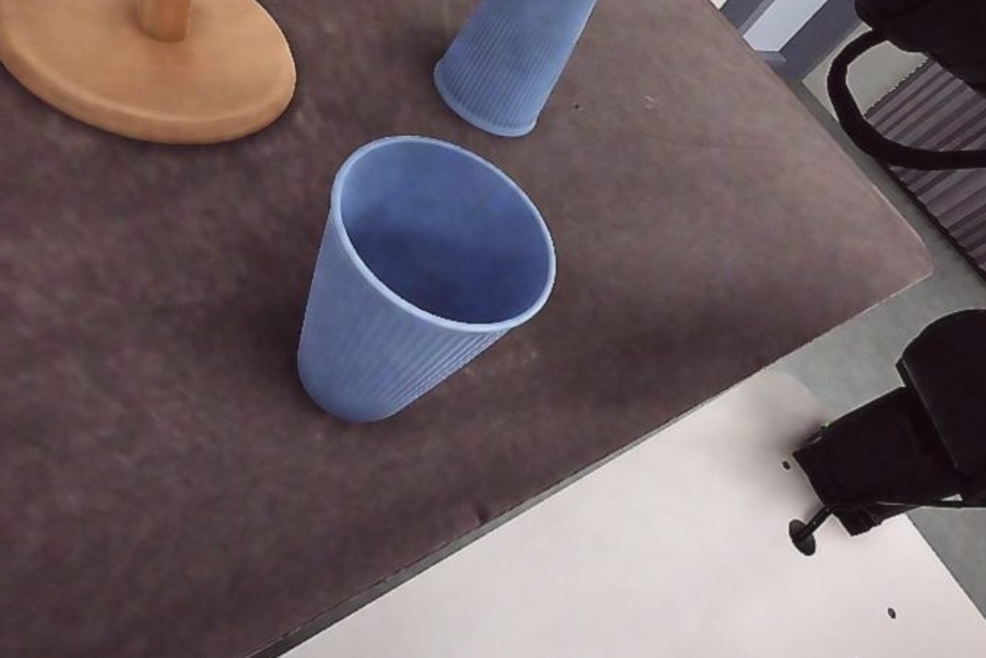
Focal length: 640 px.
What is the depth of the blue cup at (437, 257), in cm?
25.0
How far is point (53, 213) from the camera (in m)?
0.271
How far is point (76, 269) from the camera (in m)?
0.262
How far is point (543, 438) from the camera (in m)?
0.318
